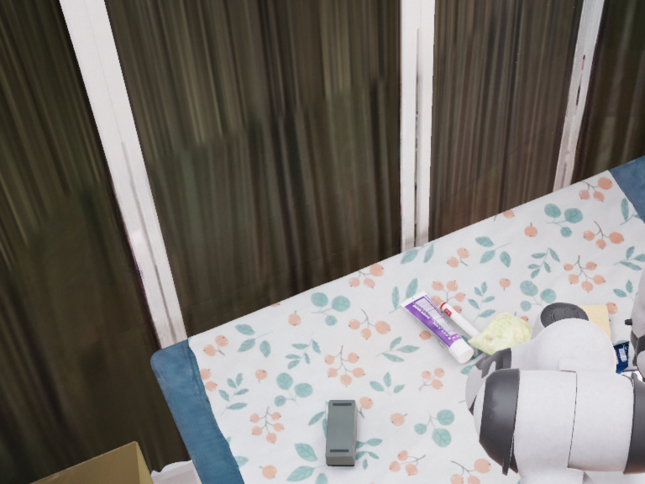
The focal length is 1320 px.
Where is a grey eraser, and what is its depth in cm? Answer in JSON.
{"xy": [346, 438], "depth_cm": 221.2}
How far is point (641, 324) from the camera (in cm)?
205.3
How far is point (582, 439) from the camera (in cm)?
146.0
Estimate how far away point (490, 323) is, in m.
2.336
